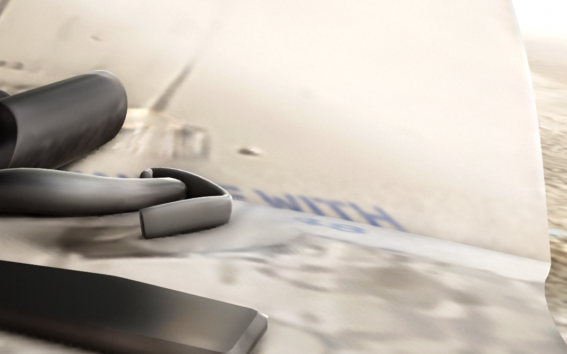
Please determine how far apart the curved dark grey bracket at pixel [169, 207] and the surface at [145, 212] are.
0.5 cm
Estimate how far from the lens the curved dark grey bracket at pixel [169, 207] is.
14.8 cm
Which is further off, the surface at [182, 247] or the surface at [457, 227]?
The surface at [457, 227]
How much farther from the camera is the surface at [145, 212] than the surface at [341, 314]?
2.1 cm
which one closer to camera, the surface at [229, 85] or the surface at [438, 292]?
The surface at [438, 292]
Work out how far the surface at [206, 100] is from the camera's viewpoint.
22.9 cm
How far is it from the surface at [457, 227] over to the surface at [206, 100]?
9.4 cm
